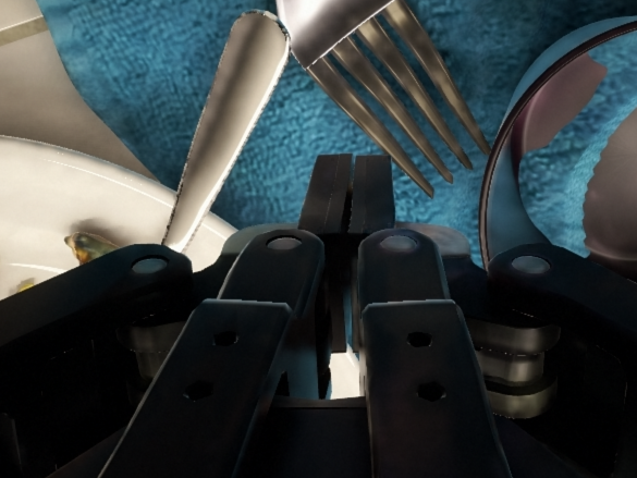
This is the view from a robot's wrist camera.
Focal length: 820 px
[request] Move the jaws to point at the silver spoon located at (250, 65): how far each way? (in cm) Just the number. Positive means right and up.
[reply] -2.3, +2.3
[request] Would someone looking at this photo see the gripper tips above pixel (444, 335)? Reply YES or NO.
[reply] YES
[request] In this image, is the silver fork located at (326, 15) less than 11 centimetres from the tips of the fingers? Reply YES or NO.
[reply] YES
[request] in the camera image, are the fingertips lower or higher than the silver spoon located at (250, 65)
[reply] lower
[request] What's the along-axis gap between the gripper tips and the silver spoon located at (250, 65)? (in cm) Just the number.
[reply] 2.0
